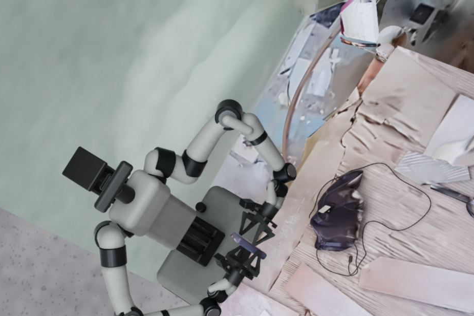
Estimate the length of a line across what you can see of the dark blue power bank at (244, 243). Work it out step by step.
Real size ≈ 14.3 cm
Opposite edges: (231, 234), (265, 257)
Apparent size = sqrt((265 - 231)^2 + (257 - 234)^2) = 41 px
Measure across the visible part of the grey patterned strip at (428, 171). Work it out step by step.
Real size ≈ 22.7 cm
Opposite edges: (399, 163), (461, 181)
Apparent size = sqrt((461 - 399)^2 + (181 - 163)^2) = 65 px
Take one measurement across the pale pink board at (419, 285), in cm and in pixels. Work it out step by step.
Real size ≈ 12.4 cm
Opposite edges: (416, 301), (425, 265)
Apparent size = sqrt((425 - 416)^2 + (301 - 265)^2) = 37 px
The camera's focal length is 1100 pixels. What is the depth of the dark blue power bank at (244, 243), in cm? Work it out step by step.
Distance from the camera = focal length * real size / apparent size = 1100 * 14.3 / 41 = 383.7 cm
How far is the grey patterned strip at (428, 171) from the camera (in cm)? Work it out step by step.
Distance from the camera = focal length * real size / apparent size = 1100 * 22.7 / 65 = 384.2 cm
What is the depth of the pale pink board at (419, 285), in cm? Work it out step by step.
Distance from the camera = focal length * real size / apparent size = 1100 * 12.4 / 37 = 368.6 cm
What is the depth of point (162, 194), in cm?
366.8
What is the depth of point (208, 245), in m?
4.40
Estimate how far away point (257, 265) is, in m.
3.69
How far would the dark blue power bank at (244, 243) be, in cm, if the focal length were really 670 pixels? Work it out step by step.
Distance from the camera = focal length * real size / apparent size = 670 * 14.3 / 41 = 233.7 cm
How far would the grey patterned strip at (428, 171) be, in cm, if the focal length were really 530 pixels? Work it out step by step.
Distance from the camera = focal length * real size / apparent size = 530 * 22.7 / 65 = 185.1 cm
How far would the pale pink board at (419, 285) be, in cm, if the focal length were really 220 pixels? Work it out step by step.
Distance from the camera = focal length * real size / apparent size = 220 * 12.4 / 37 = 73.7 cm
